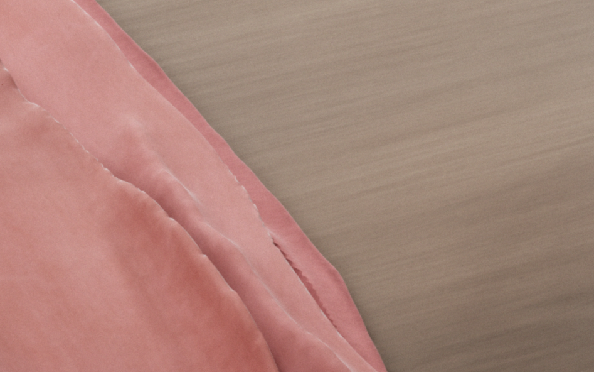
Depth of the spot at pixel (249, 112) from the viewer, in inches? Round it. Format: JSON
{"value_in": 35}
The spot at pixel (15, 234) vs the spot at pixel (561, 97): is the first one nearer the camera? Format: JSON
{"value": true}
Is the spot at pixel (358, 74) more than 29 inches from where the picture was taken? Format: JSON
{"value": true}
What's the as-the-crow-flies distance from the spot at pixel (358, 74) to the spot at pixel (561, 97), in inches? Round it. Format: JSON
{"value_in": 3}
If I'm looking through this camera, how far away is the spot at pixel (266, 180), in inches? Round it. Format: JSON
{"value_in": 34}
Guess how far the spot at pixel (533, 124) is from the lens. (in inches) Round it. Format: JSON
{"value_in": 35}
